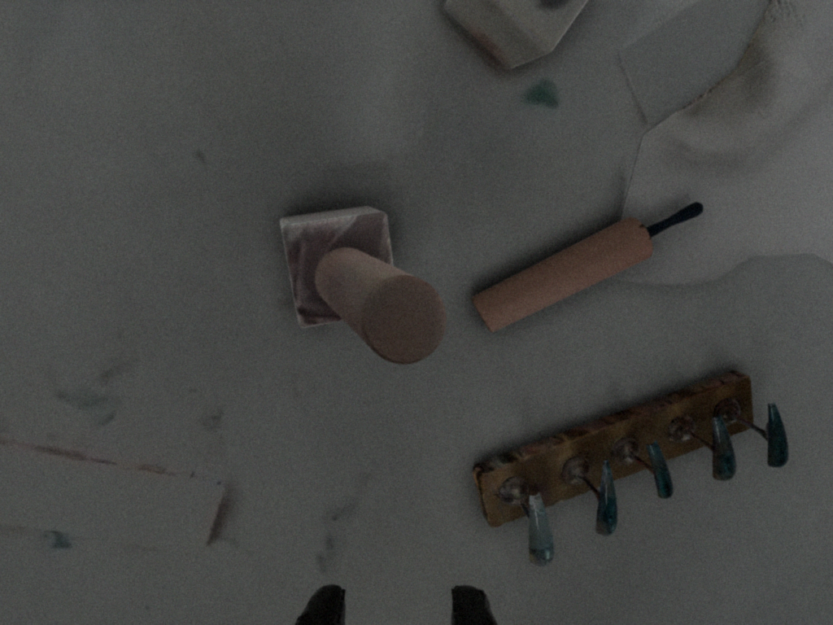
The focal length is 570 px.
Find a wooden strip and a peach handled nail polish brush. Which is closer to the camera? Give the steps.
Wooden strip: pixel (573, 464), depth ≈ 20.4 cm
Peach handled nail polish brush: pixel (538, 284), depth ≈ 18.1 cm
Compare the depths: 18.1 < 20.4
Closer to the camera: peach handled nail polish brush
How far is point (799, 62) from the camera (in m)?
0.196
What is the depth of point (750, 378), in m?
0.219
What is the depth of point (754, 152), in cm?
19.8
